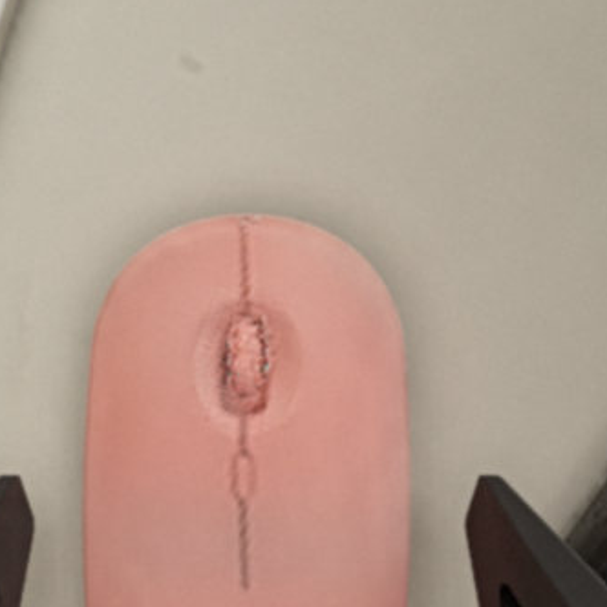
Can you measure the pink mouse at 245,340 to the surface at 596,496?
8 cm.

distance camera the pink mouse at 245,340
10 cm.

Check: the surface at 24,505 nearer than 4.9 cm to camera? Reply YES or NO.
NO.

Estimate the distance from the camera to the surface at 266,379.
11 cm.

